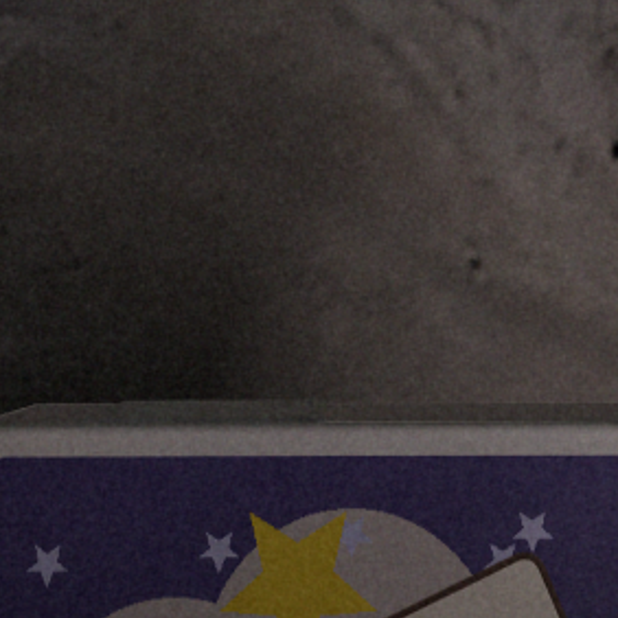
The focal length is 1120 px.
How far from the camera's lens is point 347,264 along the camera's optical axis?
0.538 ft

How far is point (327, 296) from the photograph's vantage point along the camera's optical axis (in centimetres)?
16.4

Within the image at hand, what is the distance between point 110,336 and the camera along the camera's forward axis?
0.165 meters

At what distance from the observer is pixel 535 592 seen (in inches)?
3.13

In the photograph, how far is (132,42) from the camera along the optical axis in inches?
6.48

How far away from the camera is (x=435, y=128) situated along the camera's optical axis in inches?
6.43

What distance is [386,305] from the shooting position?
0.164 m

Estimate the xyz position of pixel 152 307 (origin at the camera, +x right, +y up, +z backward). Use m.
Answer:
(-0.023, 0.000, -0.165)

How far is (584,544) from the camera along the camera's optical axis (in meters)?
0.079

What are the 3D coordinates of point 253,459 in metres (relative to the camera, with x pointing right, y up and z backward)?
(-0.004, -0.011, -0.080)

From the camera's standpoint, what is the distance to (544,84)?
163mm

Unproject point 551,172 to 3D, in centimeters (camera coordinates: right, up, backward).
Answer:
(3.6, 2.0, -16.3)
